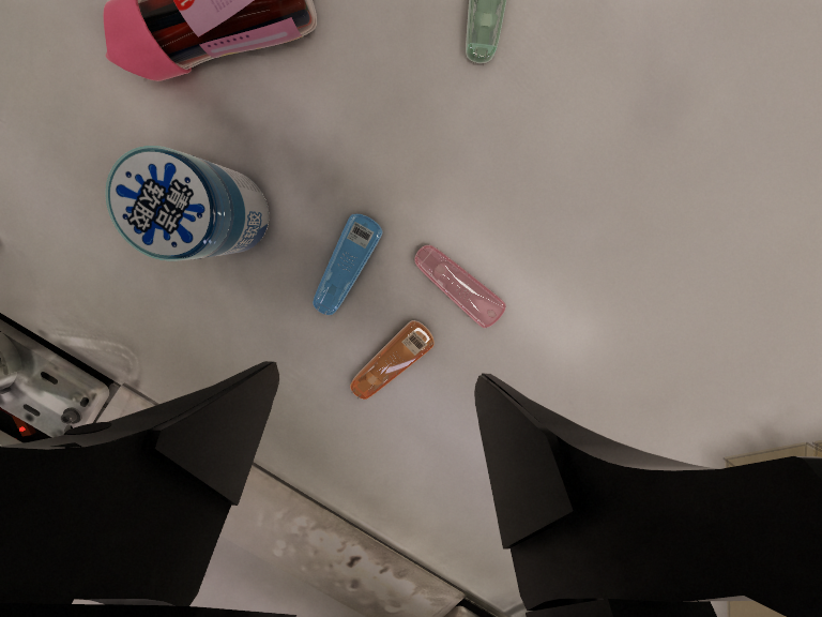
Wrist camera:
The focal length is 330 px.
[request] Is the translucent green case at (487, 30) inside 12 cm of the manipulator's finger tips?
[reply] no
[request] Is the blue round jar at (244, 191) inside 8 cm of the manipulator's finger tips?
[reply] no
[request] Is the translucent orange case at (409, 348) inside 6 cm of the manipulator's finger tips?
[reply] no
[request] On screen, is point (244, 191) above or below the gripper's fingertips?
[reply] above
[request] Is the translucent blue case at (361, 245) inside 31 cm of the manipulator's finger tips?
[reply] yes
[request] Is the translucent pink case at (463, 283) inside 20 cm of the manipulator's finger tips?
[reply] yes
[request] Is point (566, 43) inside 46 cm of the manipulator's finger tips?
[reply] yes
